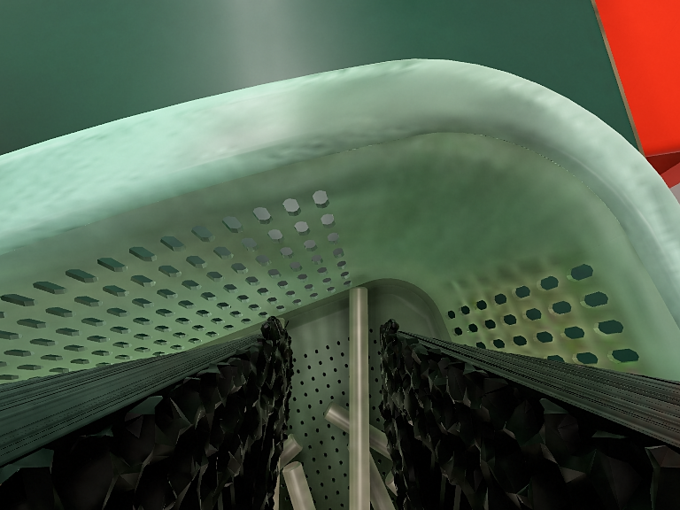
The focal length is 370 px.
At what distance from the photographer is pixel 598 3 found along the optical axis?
0.522m

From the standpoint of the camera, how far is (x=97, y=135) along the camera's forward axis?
0.058 meters

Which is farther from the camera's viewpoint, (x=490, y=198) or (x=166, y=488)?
(x=490, y=198)

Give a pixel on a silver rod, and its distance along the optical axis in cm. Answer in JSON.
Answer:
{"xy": [362, 431], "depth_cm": 11.0}

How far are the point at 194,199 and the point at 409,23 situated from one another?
146 millimetres

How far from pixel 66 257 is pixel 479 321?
0.341ft

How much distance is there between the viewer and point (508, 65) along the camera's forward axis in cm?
16.0

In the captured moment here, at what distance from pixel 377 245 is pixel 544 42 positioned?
0.130m

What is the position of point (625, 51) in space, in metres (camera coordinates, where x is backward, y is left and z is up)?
(-0.510, -0.381, 0.272)

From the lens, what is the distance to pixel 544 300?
0.087 m

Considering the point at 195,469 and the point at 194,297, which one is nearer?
the point at 195,469

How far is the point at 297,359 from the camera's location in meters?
0.133

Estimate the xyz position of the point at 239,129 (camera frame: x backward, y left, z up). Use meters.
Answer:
(-0.060, 0.016, 0.020)

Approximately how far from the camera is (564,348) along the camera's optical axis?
8.7 centimetres

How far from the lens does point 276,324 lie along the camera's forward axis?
7.4 centimetres

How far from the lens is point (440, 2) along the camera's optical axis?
16.5cm

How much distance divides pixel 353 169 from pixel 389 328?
33 mm

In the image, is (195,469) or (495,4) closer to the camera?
(195,469)
